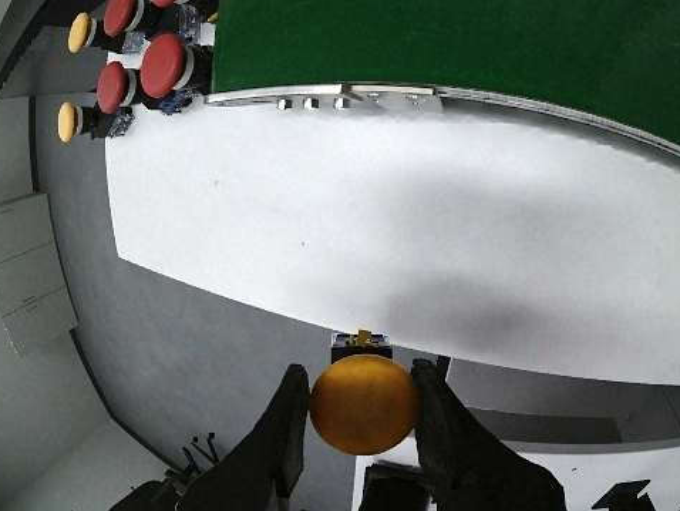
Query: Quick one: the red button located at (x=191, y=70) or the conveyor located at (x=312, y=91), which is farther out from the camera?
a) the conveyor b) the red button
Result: b) the red button
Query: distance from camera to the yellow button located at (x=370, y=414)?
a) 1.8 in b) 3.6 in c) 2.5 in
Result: b) 3.6 in
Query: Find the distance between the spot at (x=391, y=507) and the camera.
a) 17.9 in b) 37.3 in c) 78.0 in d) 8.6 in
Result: d) 8.6 in
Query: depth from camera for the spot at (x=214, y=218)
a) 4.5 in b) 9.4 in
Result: b) 9.4 in
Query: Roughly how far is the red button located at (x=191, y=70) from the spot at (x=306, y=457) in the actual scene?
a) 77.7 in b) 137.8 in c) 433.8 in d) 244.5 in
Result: a) 77.7 in
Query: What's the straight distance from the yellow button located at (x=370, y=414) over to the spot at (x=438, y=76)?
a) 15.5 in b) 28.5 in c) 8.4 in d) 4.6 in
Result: d) 4.6 in
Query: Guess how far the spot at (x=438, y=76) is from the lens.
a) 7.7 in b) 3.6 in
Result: b) 3.6 in
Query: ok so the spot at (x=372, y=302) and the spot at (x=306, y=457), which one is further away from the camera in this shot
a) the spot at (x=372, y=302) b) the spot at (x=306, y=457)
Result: b) the spot at (x=306, y=457)
